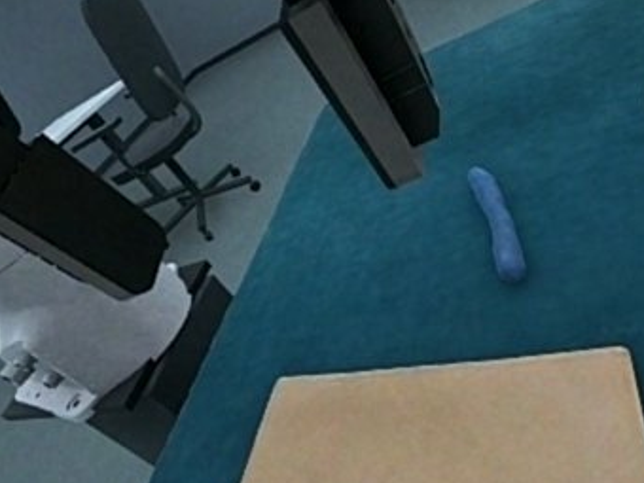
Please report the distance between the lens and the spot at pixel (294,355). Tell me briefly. Around 13.7 inches.
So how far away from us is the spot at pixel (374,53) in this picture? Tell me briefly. Approximately 2.7 inches.
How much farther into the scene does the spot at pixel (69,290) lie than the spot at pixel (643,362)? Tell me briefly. 6.9 inches more distance.
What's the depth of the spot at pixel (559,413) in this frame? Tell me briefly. I'd estimate 8.6 inches.
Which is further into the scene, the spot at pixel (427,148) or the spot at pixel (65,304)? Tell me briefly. The spot at pixel (427,148) is deeper.
